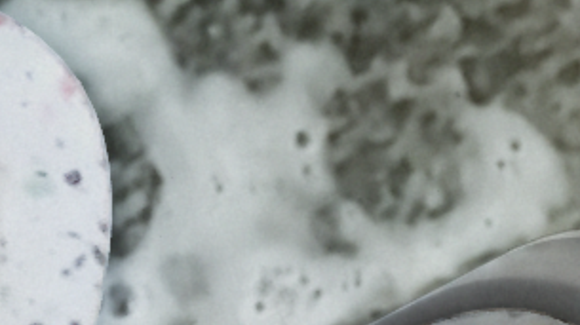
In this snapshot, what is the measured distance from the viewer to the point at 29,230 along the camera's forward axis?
0.668 metres

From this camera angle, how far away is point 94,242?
666 mm

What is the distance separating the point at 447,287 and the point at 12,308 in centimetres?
22.5

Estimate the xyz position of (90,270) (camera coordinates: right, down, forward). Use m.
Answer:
(-0.065, 0.035, 0.664)

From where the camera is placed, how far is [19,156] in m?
0.671

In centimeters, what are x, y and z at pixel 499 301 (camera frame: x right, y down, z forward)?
(8.7, 5.8, 85.1)

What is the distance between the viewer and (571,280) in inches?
32.72

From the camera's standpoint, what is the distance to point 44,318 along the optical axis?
0.662 meters

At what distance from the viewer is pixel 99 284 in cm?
66.3

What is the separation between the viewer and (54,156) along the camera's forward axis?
2.201ft

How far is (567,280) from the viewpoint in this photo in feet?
2.732

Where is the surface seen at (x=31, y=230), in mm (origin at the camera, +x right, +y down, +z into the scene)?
(-85, 22, 668)

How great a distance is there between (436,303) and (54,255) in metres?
0.223

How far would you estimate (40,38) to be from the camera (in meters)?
0.672
